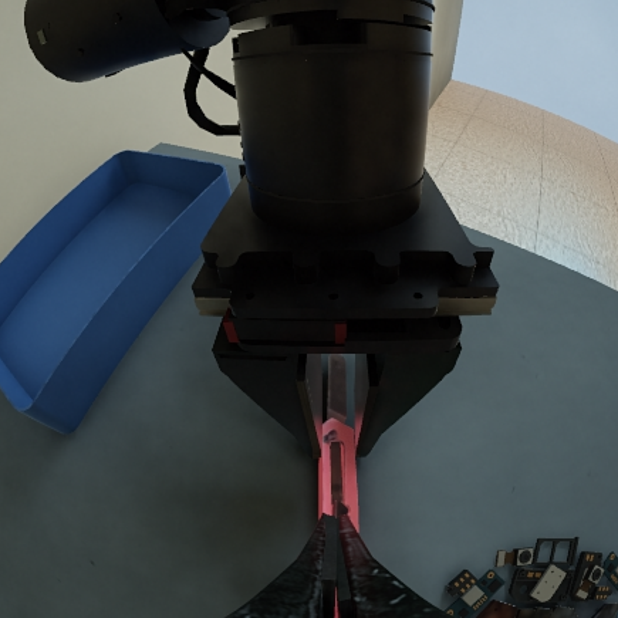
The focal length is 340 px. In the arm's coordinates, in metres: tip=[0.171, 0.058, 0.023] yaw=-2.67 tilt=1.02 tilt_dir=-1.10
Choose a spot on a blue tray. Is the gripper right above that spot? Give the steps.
Blue tray: pixel (125, 216)
Where the gripper would land: (332, 511)
Gap right in the image ≈ -0.170 m
Gap up in the image ≈ 0.195 m
Image right, in the arm's axes = (cos(yaw), sin(yaw)) = (cos(-2.67), sin(-2.67)) = (-0.891, -0.454)
Image up, in the arm's axes = (-sin(yaw), cos(yaw)) = (0.454, -0.891)
Move = gap right × image right + gap up × image up = -0.170 × (-0.891, -0.454) + 0.195 × (0.454, -0.891) = (0.240, -0.097) m
New position = tip + move = (0.171, 0.058) + (0.240, -0.097) = (0.411, -0.039) m
Distance to move = √(0.240² + (-0.097)²) = 0.259 m
Lined up (within 0.02 m)? 0.259 ≥ 0.02, so no
